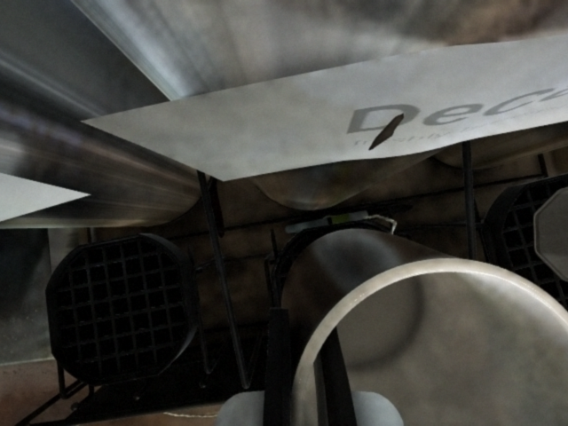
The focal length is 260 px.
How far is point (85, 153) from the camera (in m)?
0.124
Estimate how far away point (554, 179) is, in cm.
19.0
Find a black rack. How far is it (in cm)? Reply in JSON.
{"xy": [195, 380], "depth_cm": 22.9}
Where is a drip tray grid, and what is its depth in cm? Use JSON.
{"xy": [157, 364], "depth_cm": 19.0}
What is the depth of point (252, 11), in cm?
2.3
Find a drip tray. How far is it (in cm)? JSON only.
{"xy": [53, 339], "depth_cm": 19.1}
